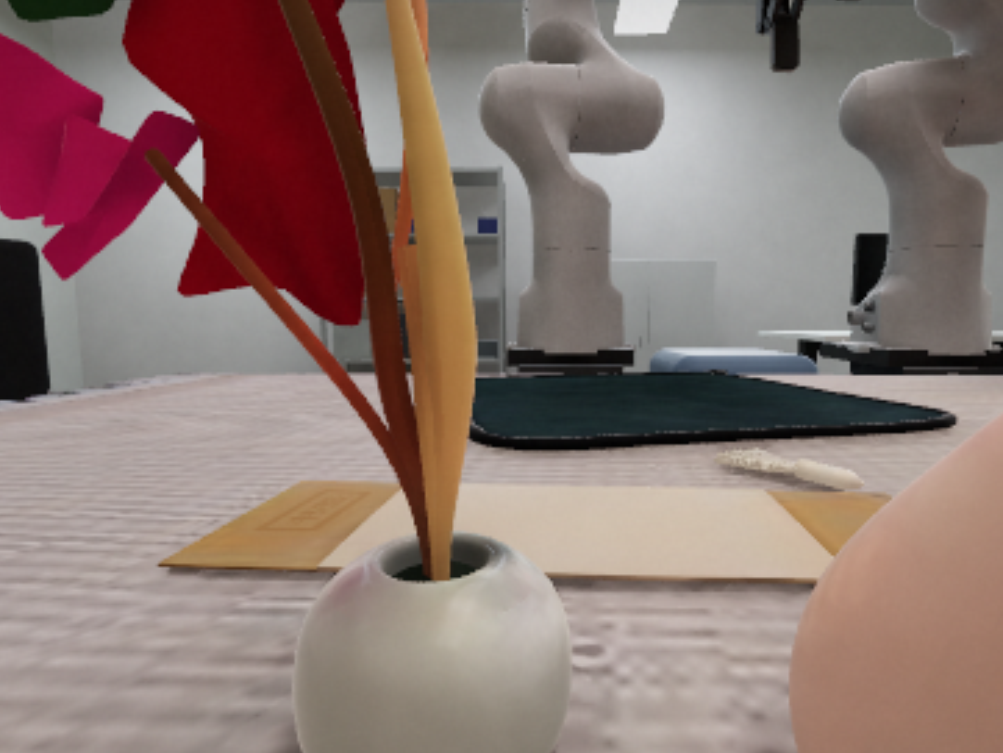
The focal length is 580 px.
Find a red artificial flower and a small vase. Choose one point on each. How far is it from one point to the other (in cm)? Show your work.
Red artificial flower: at (265, 40), depth ≈ 7.1 cm
Small vase: at (423, 687), depth ≈ 6.7 cm
Offset in the image plane ≈ 8.0 cm
Depth offset = 7.1 − 6.7 = 0.4 cm
Straight-line distance = √(offset in the image plane² + depth offset²) = √(8.0² + 0.4²) = 8.0 cm
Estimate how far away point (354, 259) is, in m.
0.082
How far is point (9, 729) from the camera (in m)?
0.090
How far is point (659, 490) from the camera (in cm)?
20.3
